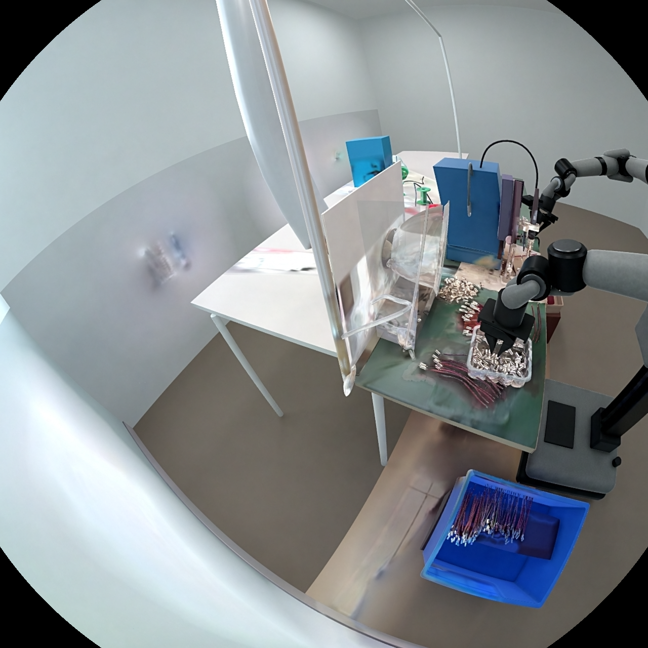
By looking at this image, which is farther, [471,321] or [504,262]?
[504,262]

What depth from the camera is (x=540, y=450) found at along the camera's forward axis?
72.1 centimetres

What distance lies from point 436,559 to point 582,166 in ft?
4.55

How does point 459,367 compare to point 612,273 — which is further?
point 459,367

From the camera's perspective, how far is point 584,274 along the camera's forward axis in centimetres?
23.6

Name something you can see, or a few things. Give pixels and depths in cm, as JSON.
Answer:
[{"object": "beige rectangular sheet", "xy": [485, 274], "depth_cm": 69.6}, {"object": "blue machine", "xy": [480, 236], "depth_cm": 65.9}]

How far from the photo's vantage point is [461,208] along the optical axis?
0.64m

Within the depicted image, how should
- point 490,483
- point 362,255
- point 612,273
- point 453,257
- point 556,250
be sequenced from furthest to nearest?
point 453,257, point 490,483, point 362,255, point 556,250, point 612,273

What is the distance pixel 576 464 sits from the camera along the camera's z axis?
61.2 centimetres

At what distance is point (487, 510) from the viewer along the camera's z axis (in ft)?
1.83

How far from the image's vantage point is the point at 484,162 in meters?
0.60

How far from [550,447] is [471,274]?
76.4cm

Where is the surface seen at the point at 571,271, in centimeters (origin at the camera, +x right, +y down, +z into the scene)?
(32.8, -6.9, 24.7)

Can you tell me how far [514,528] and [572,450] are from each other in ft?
1.51

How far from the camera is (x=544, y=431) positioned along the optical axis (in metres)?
0.77

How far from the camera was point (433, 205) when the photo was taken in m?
1.04

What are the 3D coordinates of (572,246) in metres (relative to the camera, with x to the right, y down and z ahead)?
(0.336, -0.105, 0.245)

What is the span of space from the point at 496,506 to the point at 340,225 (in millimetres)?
872
